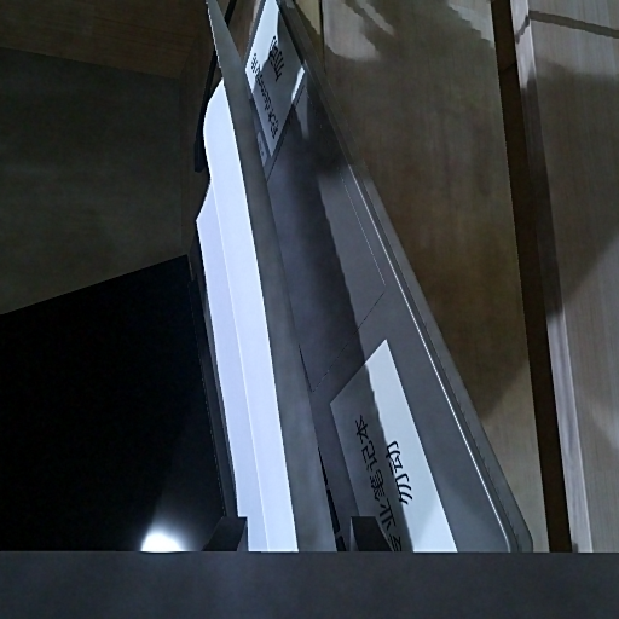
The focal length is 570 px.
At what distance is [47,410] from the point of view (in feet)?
1.403

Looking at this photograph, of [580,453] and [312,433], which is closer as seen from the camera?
[312,433]

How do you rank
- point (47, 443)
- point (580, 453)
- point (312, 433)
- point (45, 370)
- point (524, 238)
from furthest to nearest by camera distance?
point (524, 238) → point (45, 370) → point (47, 443) → point (580, 453) → point (312, 433)

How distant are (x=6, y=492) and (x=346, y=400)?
301 millimetres

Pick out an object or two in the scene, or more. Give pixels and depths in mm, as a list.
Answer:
- white paper (246, 241): 279 mm

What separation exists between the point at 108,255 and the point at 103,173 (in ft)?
0.319

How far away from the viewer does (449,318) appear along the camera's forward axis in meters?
0.328

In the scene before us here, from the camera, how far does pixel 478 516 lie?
0.156m

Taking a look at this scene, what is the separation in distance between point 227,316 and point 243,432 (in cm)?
7.7

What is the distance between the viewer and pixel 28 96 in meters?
0.668

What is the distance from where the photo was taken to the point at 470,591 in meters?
0.019

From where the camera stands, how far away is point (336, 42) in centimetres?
32.4

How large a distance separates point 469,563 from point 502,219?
14.23 inches

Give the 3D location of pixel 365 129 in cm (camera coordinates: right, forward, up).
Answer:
(3.2, 32.4, 10.3)

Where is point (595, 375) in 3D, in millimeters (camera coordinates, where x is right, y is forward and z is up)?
(188, 371, -43)

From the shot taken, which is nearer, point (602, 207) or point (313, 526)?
point (313, 526)

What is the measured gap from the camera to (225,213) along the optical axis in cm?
30.4

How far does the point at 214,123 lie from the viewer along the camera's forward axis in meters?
0.330
